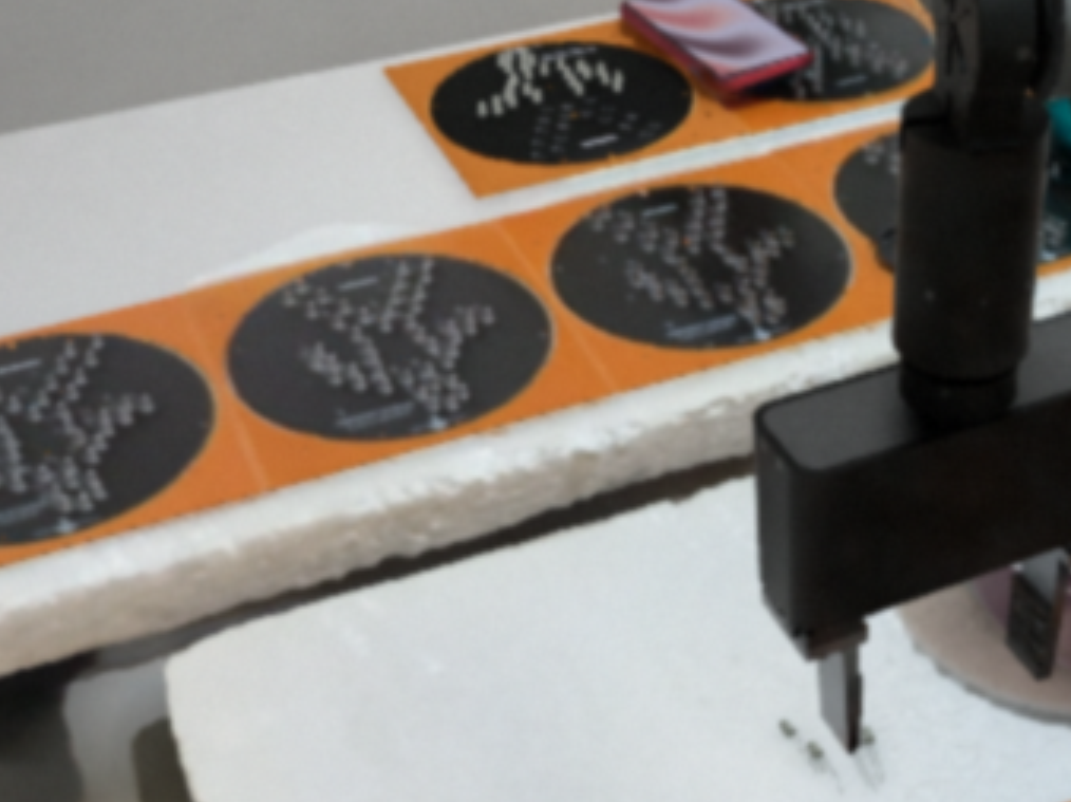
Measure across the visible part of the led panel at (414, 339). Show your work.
Physical size ≈ 20.0 cm
Endpoints: (226, 393), (554, 300)
Size in pixels = √((554 - 226)² + (393 - 300)²) = 341 px
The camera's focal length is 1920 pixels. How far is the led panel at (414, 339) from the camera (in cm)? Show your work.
Depth = focal length × physical size / size in pixels = 1920 × 20.0 / 341 = 112.6 cm
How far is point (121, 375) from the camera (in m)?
1.092
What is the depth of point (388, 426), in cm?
105.5
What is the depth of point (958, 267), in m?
0.620
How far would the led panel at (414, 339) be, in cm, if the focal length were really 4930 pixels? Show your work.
Depth = focal length × physical size / size in pixels = 4930 × 20.0 / 341 = 289.1 cm
